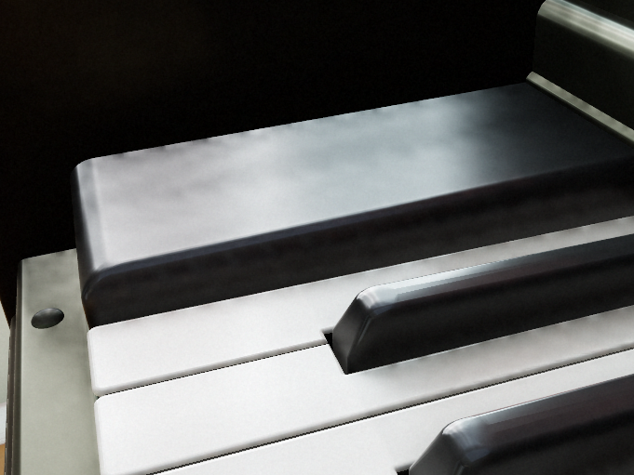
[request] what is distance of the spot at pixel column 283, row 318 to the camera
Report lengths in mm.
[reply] approximately 172 mm
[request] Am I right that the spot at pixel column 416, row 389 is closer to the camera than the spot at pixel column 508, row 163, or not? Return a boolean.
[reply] true
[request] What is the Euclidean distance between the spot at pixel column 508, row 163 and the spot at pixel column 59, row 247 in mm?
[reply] approximately 133 mm
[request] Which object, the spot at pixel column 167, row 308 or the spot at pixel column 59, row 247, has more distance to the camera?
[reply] the spot at pixel column 59, row 247
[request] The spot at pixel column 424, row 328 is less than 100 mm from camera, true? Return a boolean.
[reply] false
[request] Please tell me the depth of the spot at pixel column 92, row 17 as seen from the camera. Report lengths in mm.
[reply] approximately 207 mm
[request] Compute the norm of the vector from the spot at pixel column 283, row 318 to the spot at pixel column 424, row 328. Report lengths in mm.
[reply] approximately 32 mm
